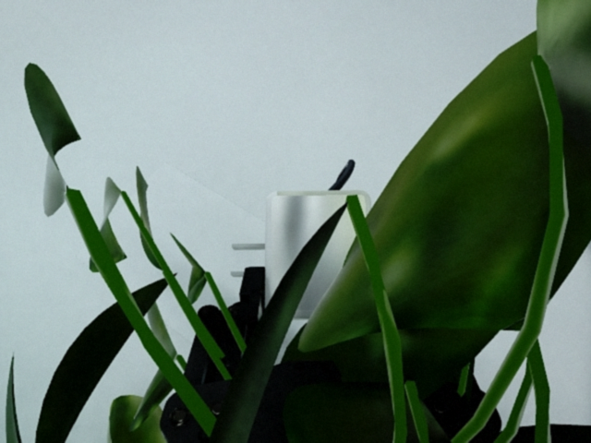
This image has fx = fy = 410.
Q1. At what distance from the camera does the green potted plant at pixel (491, 260) appear?
(1) 6.9 centimetres
(2) 2.2 centimetres
(3) 3.9 centimetres
(4) 1.2 centimetres
A1. 1

Q2. How far off is the spot at pixel (289, 270) from whoever took this picture?
(1) 8.3 centimetres
(2) 4.8 centimetres
A2. 2

Q3. Calculate the distance from the spot at pixel (575, 149) to the green potted plant at pixel (491, 260).
(1) 2.2 centimetres
(2) 8.3 centimetres
(3) 4.3 centimetres
(4) 1.1 centimetres
A3. 1

Q4. camera to the spot at pixel (452, 41) distance pls
(1) 29.4 centimetres
(2) 43.8 centimetres
(3) 97.8 centimetres
(4) 65.5 centimetres
A4. 2

Q5. Range to the spot at pixel (386, 81)?
(1) 26.6 centimetres
(2) 41.7 centimetres
A5. 2

Q6. Estimate the distance from the camera to the spot at pixel (575, 149).
(1) 11.2 centimetres
(2) 6.5 centimetres
(3) 3.7 centimetres
A6. 2

